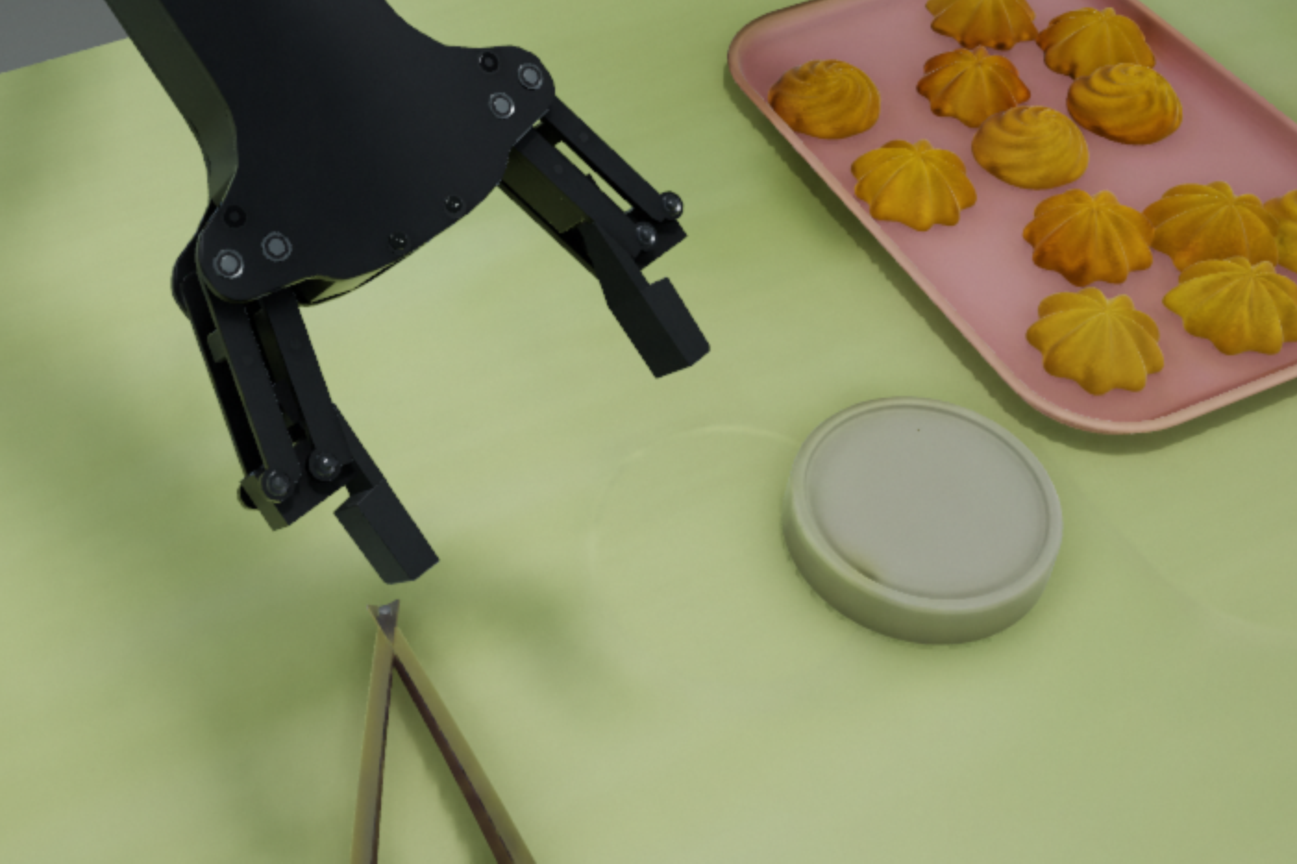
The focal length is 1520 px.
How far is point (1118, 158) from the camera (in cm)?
56.8
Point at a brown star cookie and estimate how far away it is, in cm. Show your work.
Position in the image: (1109, 254)
Edges: (1021, 234), (1151, 242)
Size in pixels = √((1151 - 1021)² + (242 - 234)²) = 130 px
Physical size ≈ 4.3 cm
Depth = focal length · physical size / size in pixels = 1520 · 4.3 / 130 = 50.3 cm
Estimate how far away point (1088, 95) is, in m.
0.580
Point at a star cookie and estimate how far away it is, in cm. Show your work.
Position in the image: (1000, 24)
Edges: (930, 14), (1036, 14)
Size in pixels = 1036 - 930 = 106 px
Physical size ≈ 4.2 cm
Depth = focal length · physical size / size in pixels = 1520 · 4.2 / 106 = 60.2 cm
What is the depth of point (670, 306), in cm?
32.9
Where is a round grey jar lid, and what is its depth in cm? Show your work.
Position in the image: (963, 517)
Edges: (790, 476), (1054, 564)
Size in pixels = √((1054 - 790)² + (564 - 476)²) = 278 px
Physical size ≈ 7.7 cm
Depth = focal length · physical size / size in pixels = 1520 · 7.7 / 278 = 42.1 cm
